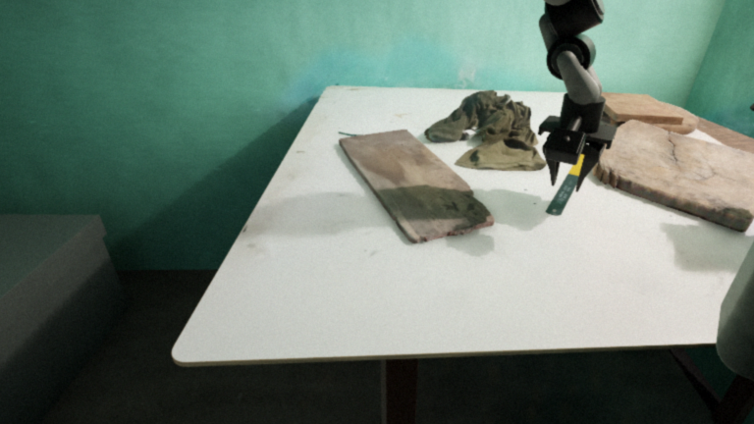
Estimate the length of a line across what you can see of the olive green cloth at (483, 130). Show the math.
True span ≈ 21.9 cm
Edge pixels: (426, 130), (531, 130)
Span in pixels = 531 − 426 = 105 px
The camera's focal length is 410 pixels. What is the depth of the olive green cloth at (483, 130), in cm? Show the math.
Depth = focal length × true span / span in pixels = 410 × 21.9 / 105 = 85.5 cm
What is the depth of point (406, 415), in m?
0.61
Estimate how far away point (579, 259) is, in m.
0.53
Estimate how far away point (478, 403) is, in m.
1.09
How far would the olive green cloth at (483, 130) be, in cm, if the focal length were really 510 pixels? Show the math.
Depth = focal length × true span / span in pixels = 510 × 21.9 / 105 = 106.4 cm
